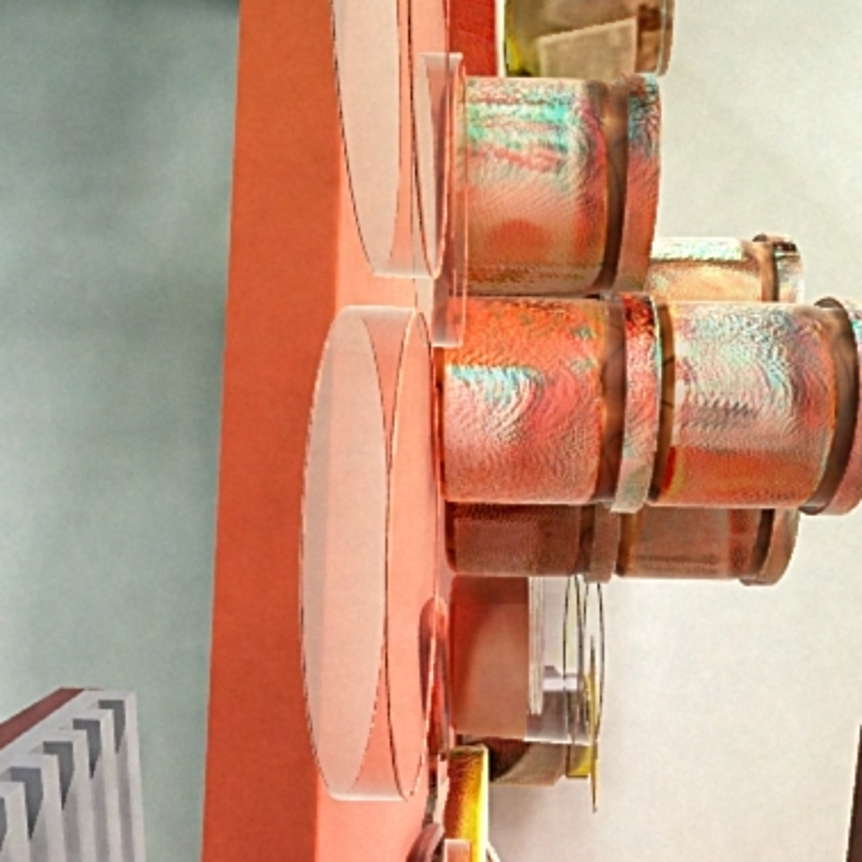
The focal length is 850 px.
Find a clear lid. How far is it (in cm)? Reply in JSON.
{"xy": [375, 557], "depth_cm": 11.3}
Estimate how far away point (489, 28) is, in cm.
35.4
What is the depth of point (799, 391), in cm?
30.5
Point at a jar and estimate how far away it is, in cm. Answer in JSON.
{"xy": [537, 245], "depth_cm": 32.7}
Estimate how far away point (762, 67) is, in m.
0.739
